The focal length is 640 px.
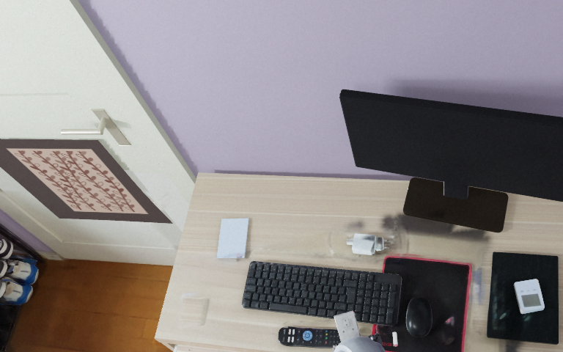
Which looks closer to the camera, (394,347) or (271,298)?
(394,347)

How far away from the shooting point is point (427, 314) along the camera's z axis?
147.9 cm

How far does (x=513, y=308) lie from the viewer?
57.40 inches

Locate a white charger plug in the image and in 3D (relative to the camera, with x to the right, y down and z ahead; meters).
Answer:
[368,248], at (0.217, 0.182, 1.595)

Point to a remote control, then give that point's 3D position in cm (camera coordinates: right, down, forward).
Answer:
(322, 342), at (9.8, 39.3, 151.0)

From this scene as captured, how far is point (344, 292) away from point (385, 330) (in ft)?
0.43

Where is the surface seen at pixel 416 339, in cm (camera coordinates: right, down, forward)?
(31.2, 38.0, 148.3)

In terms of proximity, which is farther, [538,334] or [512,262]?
[512,262]

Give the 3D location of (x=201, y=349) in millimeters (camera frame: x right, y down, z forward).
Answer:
(-211, 455, 1677)

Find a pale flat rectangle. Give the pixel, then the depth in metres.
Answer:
(229, 229), 1.735 metres

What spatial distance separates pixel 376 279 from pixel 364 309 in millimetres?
80

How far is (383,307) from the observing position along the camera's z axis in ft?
4.99

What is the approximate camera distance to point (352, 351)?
44.09 inches

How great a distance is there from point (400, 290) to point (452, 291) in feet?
0.40

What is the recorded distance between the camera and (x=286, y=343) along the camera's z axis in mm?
1534

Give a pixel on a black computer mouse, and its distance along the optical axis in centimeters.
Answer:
(418, 311), 148.1 centimeters

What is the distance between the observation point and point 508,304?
4.805 ft

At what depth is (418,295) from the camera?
1.53 metres

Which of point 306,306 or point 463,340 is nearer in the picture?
point 463,340

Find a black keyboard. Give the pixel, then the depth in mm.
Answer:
(310, 284), 1586 mm

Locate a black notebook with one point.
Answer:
(534, 265)

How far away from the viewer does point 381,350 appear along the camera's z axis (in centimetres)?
114.9

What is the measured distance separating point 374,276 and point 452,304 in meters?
0.19
